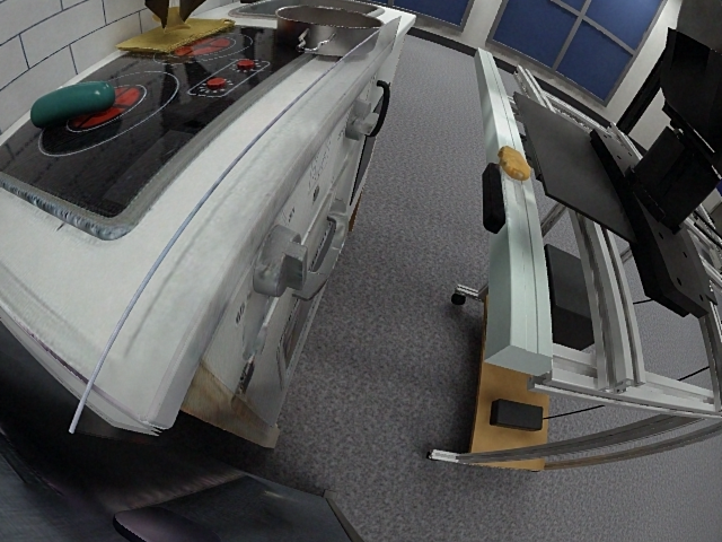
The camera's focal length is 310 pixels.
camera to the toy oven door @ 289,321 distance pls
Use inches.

about 11.3 in

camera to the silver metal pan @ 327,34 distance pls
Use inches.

about 7.5 in

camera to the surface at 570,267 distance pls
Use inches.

about 22.4 in

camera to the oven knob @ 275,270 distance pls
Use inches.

about 6.2 in

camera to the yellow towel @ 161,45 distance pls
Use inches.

about 7.5 in

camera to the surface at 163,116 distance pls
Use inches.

about 5.4 in

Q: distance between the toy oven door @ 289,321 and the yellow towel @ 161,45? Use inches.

about 11.5 in

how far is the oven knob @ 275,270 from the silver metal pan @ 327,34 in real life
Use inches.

about 7.3 in

